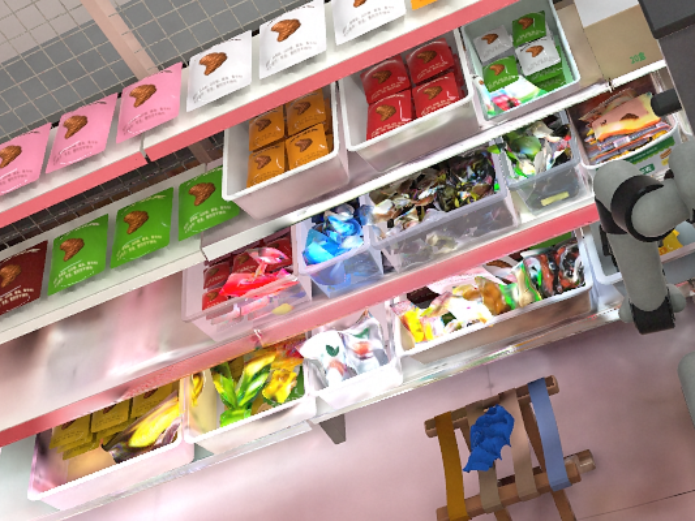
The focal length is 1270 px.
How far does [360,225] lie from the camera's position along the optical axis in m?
2.703

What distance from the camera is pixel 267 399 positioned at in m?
2.918

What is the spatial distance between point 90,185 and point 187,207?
0.215 m

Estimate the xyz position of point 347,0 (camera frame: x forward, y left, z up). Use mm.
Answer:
(2497, 0, 513)

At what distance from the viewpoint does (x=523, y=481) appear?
7.759 ft

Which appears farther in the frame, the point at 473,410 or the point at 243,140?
the point at 243,140

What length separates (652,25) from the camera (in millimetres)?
1574

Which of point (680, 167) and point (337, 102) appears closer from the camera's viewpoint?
point (680, 167)

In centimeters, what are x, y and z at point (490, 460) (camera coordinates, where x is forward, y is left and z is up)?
(240.0, -27.2, -37.9)

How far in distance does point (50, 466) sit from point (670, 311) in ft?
5.372

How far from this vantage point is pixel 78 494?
3013mm

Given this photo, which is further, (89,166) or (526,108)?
(89,166)

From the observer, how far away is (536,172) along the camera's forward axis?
256.1cm

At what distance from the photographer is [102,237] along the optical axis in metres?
2.828

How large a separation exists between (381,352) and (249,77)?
701 mm

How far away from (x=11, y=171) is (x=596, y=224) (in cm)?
128.2

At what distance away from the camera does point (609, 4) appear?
2.367 meters
